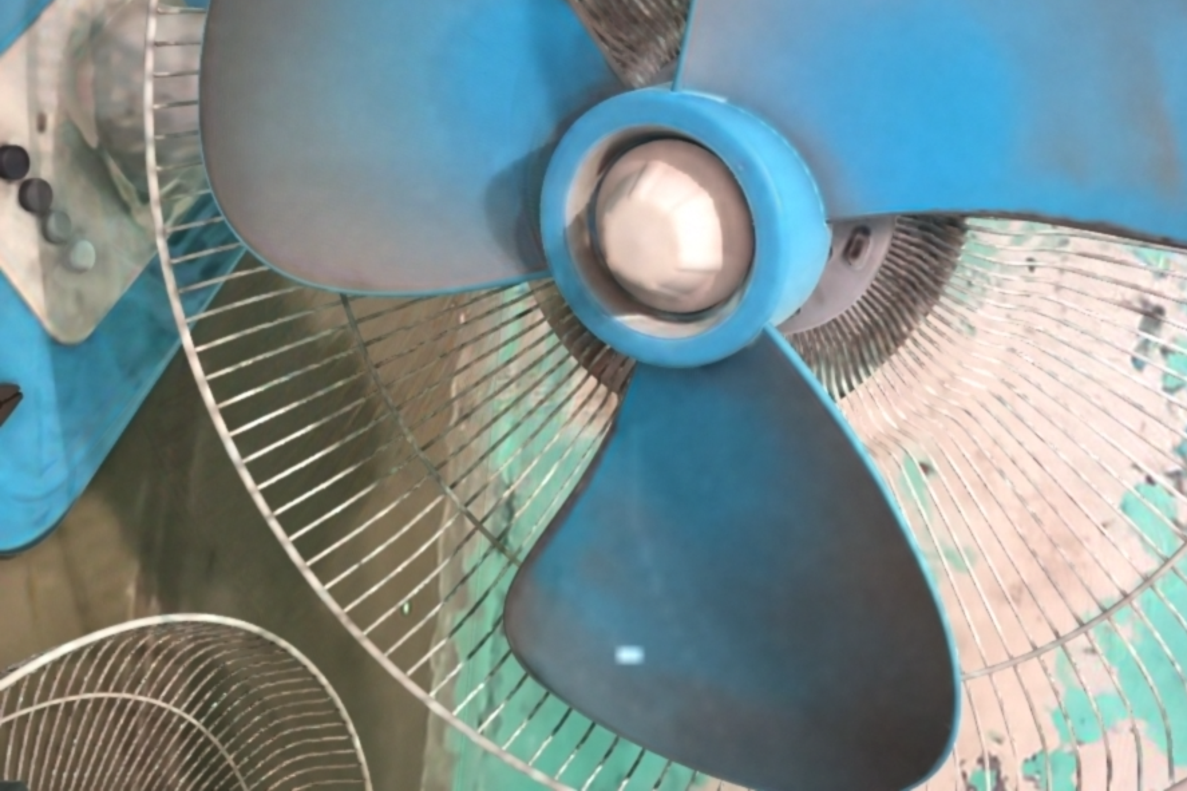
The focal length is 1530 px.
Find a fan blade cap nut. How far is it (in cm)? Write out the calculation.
Pixel: (685, 264)
Opposite edges: (646, 143), (702, 308)
Size in the image = √((702 − 646)² + (308 − 143)²) = 174 px
True size ≈ 4.8 cm
Distance = focal length × true size ÷ size in the image = 1530 × 4.8 ÷ 174 = 42.2 cm
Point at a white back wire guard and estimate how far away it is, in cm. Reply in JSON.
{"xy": [835, 284], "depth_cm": 46.7}
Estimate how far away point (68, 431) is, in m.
0.635
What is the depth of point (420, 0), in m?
0.461
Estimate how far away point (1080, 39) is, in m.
0.375
